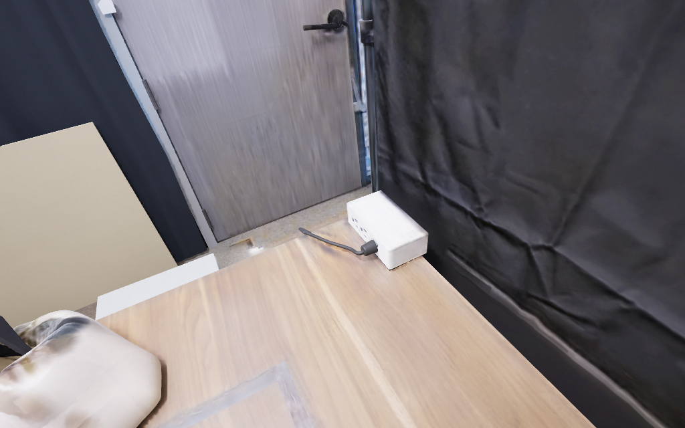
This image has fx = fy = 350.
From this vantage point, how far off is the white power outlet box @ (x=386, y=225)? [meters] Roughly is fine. 0.6
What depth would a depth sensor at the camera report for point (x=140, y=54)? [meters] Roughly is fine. 1.3
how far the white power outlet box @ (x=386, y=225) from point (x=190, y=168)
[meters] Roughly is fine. 1.4
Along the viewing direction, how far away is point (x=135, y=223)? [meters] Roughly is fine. 1.6
